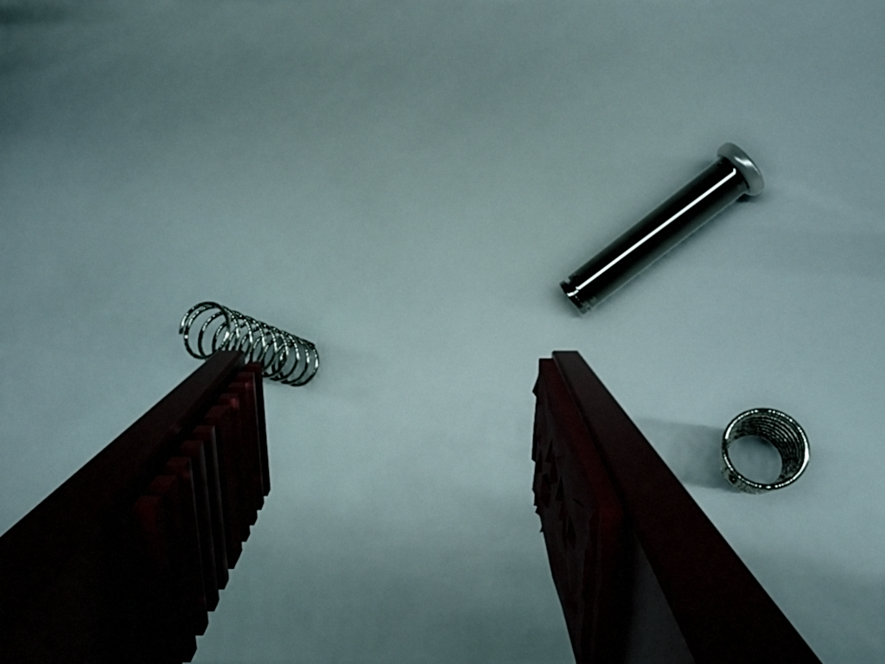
Where is the silver metal pin left-right relative to the gripper fingers, and how far?
(1) 5.9 cm to the right (2) 5.9 cm to the left
Answer:
1
In the left-right direction, how far is the coil spring seen at column 234, row 313 from the fingers?
(1) 5.2 cm to the left (2) 5.2 cm to the right
Answer:
1
Please say distance from gripper finger tip until the spot at column 880, row 380.
(1) 6.5 cm (2) 30.0 cm (3) 3.0 cm (4) 14.0 cm
Answer:
4
Is the spot at column 0, row 9 at a distance of less than 20 cm from the tips of the gripper fingers?
(1) Yes (2) No
Answer:
2
Side of the spot at column 296, row 417 with respect to the end effector: left or right?
(1) left (2) right
Answer:
1
Would the gripper still be short of the silver metal pin after advancing 20 cm in the direction it points?
(1) Yes (2) No
Answer:
2
